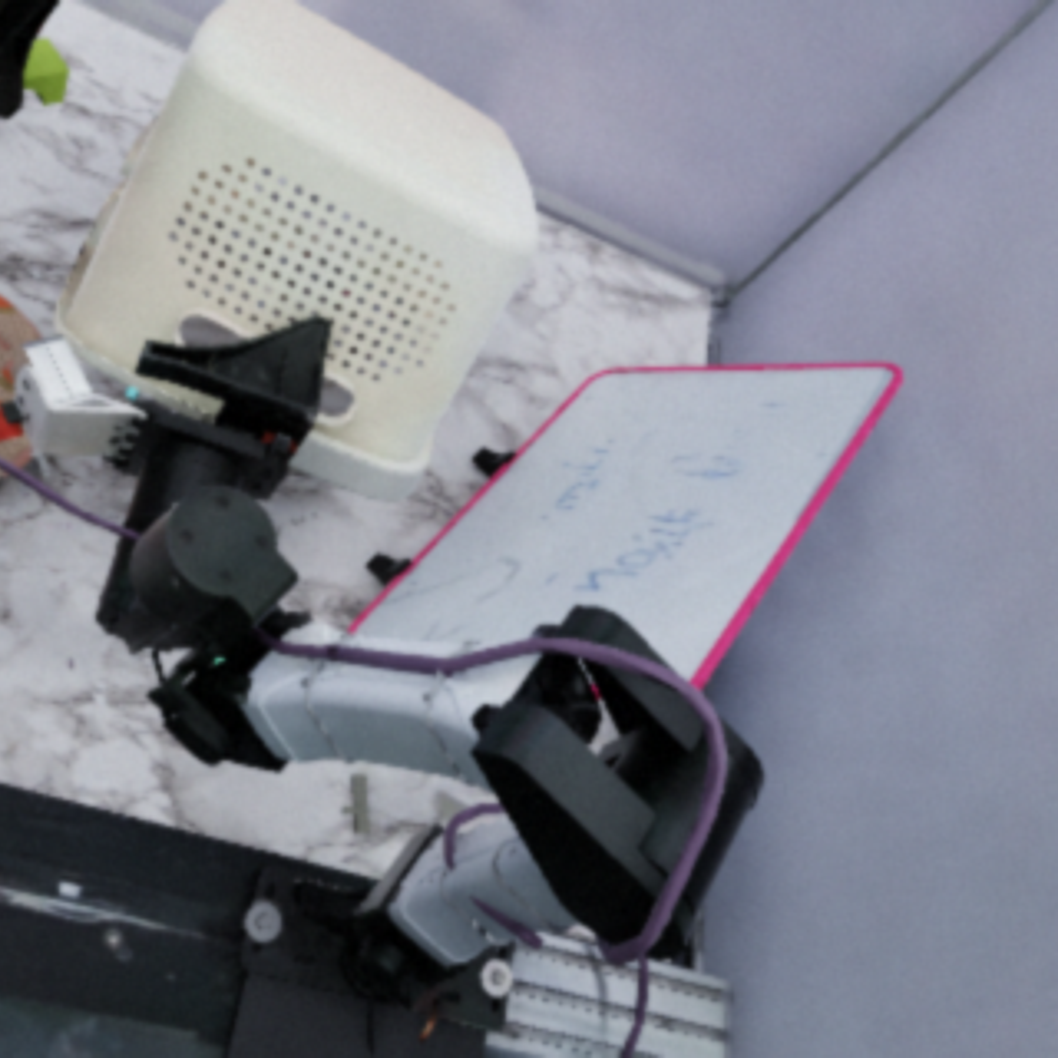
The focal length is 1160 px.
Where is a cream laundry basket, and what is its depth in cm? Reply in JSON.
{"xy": [243, 74], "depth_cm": 65.0}
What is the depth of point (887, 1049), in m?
0.792
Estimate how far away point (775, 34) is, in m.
1.045
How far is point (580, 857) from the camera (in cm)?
47.8
